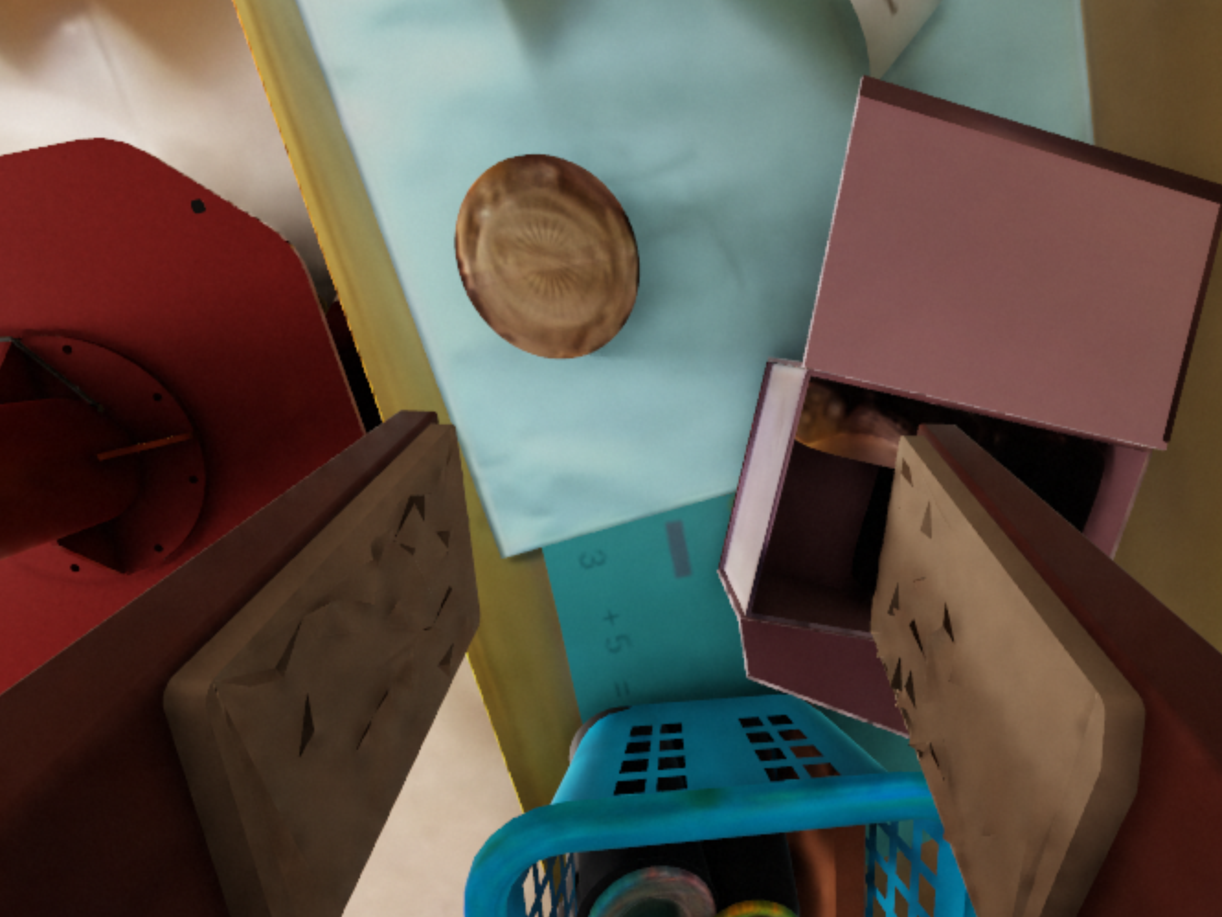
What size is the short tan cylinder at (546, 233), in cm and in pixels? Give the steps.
Real size ~ 6.5 cm
Edge pixels: (546, 154), (546, 357)
Apparent size = 357 - 154 = 203 px
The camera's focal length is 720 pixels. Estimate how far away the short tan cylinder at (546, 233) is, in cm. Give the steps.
Depth = focal length * real size / apparent size = 720 * 6.5 / 203 = 23.1 cm
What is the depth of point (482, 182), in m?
0.237
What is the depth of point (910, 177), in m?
0.250
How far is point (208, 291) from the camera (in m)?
0.719
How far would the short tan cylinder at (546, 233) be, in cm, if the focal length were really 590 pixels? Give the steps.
Depth = focal length * real size / apparent size = 590 * 6.5 / 203 = 18.9 cm
